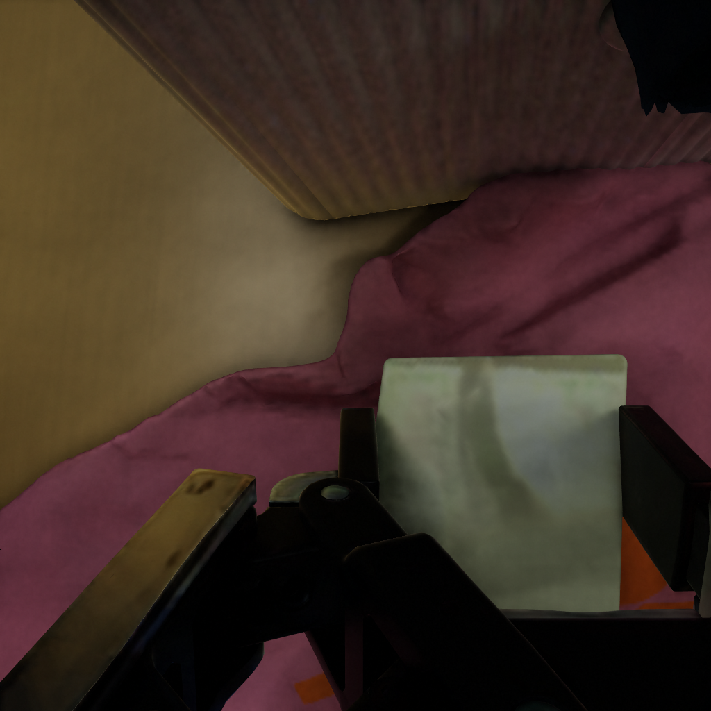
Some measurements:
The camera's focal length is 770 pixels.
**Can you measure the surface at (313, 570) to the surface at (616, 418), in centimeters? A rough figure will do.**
8 centimeters

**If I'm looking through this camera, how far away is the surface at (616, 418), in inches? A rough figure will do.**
7 inches

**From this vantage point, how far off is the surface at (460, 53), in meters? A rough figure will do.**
0.14 meters

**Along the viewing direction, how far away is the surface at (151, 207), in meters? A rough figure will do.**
0.26 meters

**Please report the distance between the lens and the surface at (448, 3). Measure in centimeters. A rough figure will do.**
12 centimeters

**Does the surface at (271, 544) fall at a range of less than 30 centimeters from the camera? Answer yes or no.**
Yes

